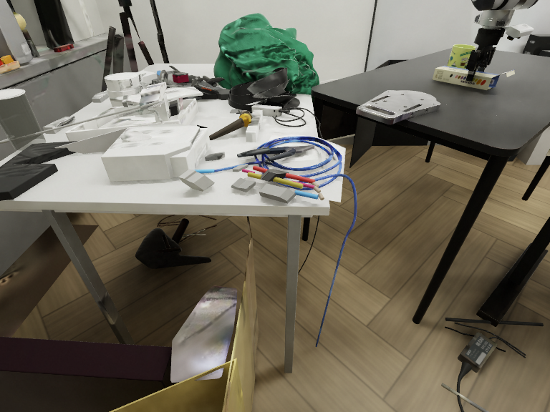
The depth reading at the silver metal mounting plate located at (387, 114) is 35.8 inches.
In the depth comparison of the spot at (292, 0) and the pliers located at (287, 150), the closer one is the pliers located at (287, 150).
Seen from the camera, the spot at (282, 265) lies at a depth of 57.4 inches.
